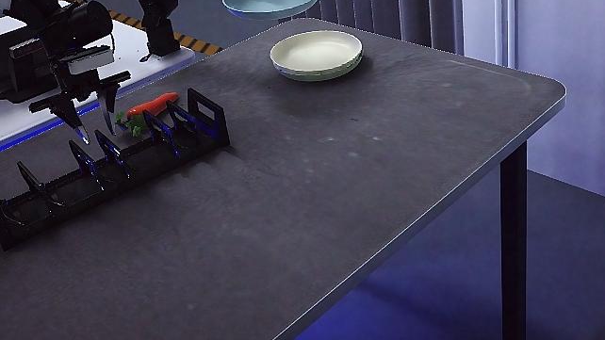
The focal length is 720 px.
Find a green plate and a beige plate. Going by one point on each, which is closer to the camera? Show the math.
Green plate: at (325, 76), depth ~ 146.0 cm
Beige plate: at (309, 46), depth ~ 161.1 cm
Comparison: 146.0 < 161.1
Closer: green plate
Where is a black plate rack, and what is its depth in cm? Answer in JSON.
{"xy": [112, 177], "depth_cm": 121.1}
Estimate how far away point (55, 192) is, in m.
1.187
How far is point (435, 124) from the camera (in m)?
1.283
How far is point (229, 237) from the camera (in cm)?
104.6
